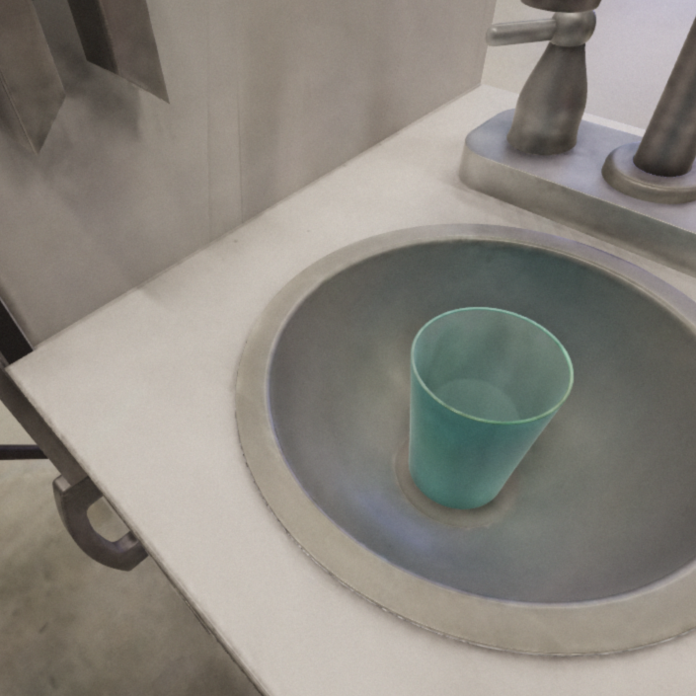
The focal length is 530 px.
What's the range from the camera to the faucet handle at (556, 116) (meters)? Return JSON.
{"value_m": 0.232}
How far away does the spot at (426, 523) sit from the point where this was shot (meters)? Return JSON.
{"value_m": 0.205}
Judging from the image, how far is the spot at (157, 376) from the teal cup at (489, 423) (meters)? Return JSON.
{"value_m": 0.109}
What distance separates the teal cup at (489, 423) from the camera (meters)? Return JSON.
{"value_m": 0.156}
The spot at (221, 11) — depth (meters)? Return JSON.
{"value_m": 0.182}
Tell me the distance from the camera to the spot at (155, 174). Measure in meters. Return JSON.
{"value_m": 0.192}
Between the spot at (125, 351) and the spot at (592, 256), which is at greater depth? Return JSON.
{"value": "spot at (592, 256)"}
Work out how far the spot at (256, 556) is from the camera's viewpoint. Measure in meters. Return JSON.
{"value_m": 0.136}
